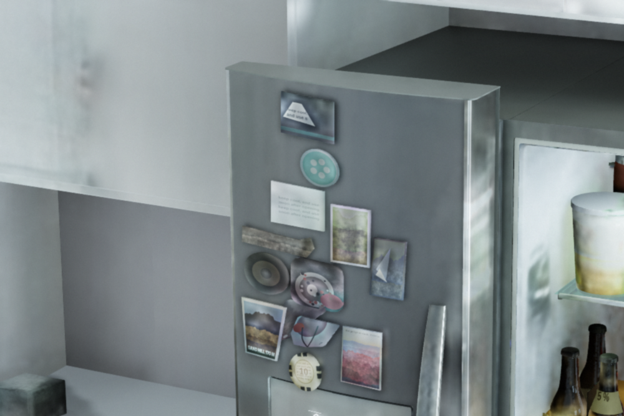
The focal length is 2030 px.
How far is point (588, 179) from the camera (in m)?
3.147
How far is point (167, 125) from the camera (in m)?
3.538
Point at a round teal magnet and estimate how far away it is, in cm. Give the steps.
Location: (315, 166)
Edge pixels: (304, 152), (335, 183)
Size in pixels = sqrt((335 - 304)^2 + (183 - 152)^2) = 44 px
Real size ≈ 6.4 cm
Distance = focal length * real size / size in pixels = 2030 * 6.4 / 44 = 295.3 cm
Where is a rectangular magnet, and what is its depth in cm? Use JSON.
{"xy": [304, 114], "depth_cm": 290.2}
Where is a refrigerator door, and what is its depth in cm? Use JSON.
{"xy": [448, 192], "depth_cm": 283.3}
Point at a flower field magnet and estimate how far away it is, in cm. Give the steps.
Location: (369, 353)
Edge pixels: (360, 386), (362, 328)
Size in pixels = sqrt((362 - 360)^2 + (386 - 328)^2) = 58 px
Real size ≈ 8.9 cm
Distance = focal length * real size / size in pixels = 2030 * 8.9 / 58 = 311.5 cm
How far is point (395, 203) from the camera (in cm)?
287.0
